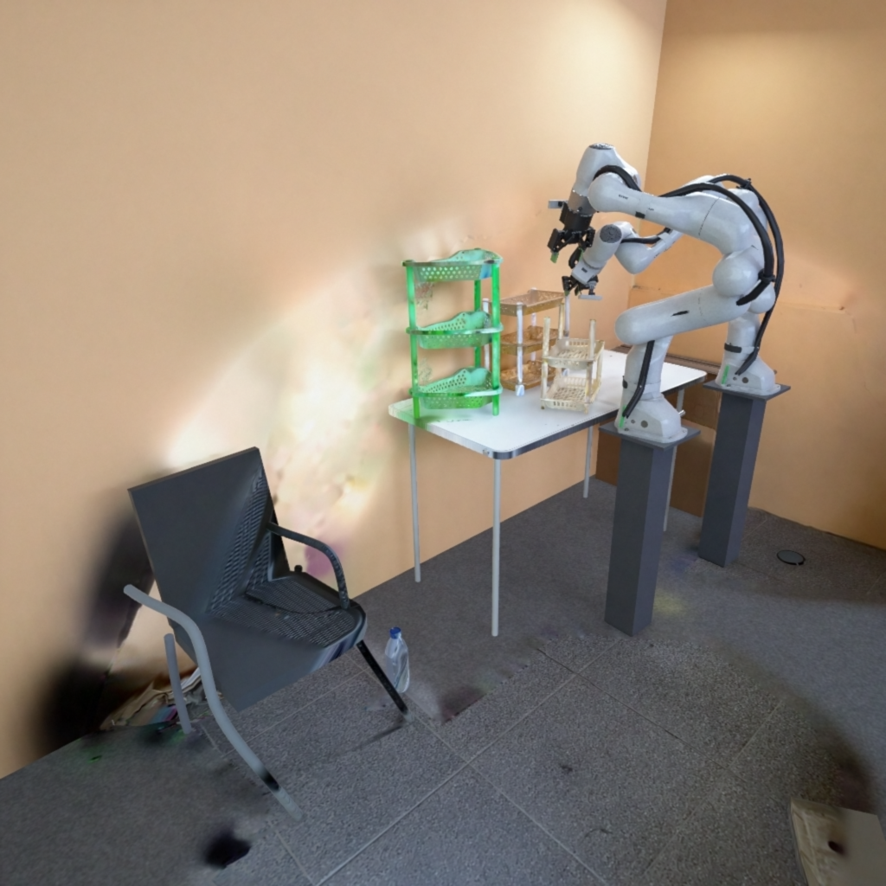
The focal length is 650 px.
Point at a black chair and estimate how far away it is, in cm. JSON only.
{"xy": [215, 534], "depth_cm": 180.8}
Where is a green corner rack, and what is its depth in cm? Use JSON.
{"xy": [476, 325], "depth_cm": 235.9}
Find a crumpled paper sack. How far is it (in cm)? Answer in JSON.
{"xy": [157, 707], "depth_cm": 195.6}
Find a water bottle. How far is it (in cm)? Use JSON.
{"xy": [394, 672], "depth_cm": 201.8}
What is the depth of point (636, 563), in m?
2.16
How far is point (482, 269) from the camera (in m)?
2.04
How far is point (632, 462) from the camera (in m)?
2.06
